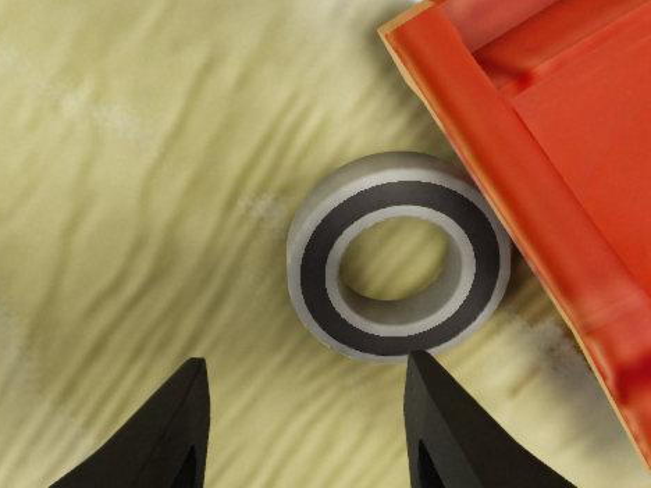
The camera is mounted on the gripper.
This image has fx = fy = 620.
Find the gripper displacement, left-right and up-down in the camera view, that aligns it with the silver black bearing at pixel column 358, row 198.

Right by 1.2 cm, up by 1.5 cm

You're trying to reach pixel column 237, row 463. Move left or right?

Left

Distance the end effector must still advance to draw level with the silver black bearing?

4.3 cm

How much left-right adjustment before the fingers are lined up with pixel column 523, row 391?

Right by 6.5 cm

up or down in the cam view to aim at pixel column 237, row 463

Down

Measure the sideways offset of pixel column 387, row 306 from the jaws.

Right by 2.2 cm

With 10 cm more along my pointing direction, would I still be short of pixel column 523, row 391? Write 1 for yes and 0 for no.

0

Suppose you drive the end effector forward by 3 cm. Would you still come up short of pixel column 387, row 306? Write 1 for yes and 0 for no.

1

